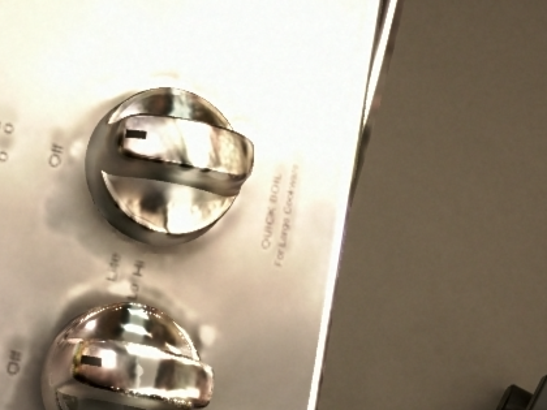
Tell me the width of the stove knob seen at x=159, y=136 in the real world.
4.9cm.
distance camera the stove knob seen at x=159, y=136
45.1cm.
